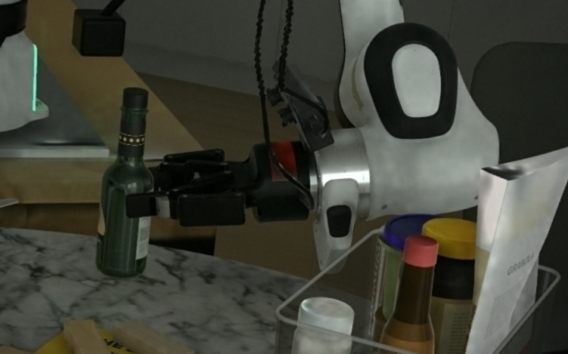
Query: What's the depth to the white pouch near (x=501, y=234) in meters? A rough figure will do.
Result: 1.3 meters
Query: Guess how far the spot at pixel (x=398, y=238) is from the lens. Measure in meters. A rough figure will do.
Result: 1.5 meters
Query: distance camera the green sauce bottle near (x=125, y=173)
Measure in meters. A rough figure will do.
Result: 1.6 meters
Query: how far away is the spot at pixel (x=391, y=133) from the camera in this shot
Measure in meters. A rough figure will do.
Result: 1.6 meters
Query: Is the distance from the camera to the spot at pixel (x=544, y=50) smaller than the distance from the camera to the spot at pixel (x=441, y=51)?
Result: no
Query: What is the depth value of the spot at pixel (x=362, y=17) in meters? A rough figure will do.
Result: 1.8 meters
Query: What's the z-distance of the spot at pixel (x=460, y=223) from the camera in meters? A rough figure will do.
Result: 1.4 meters
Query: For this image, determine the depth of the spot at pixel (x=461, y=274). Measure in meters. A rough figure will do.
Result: 1.4 meters
